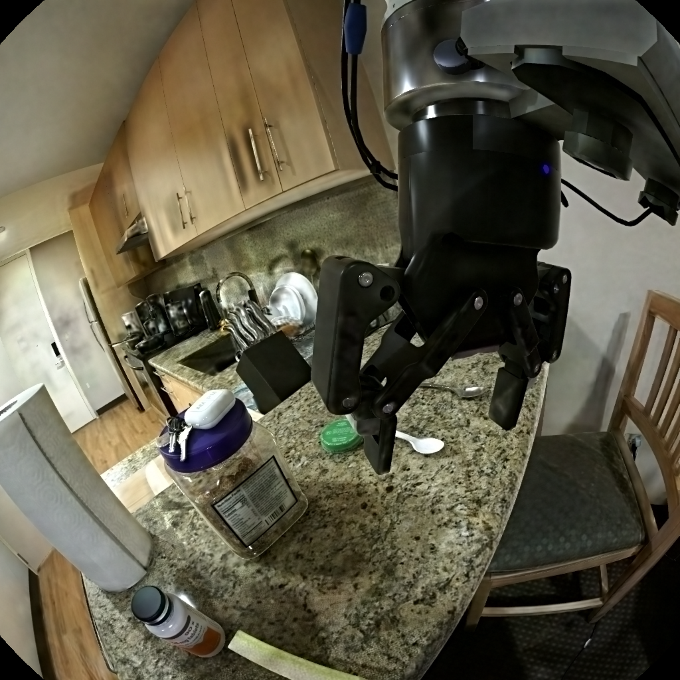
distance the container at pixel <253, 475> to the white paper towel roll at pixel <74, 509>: 24 cm
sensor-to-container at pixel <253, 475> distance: 30 cm
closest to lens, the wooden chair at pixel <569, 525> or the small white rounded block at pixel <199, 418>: The small white rounded block
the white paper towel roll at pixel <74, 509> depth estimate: 23 cm
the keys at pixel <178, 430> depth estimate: 29 cm
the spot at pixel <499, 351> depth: 17 cm
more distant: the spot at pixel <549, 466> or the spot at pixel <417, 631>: The spot at pixel <549, 466>
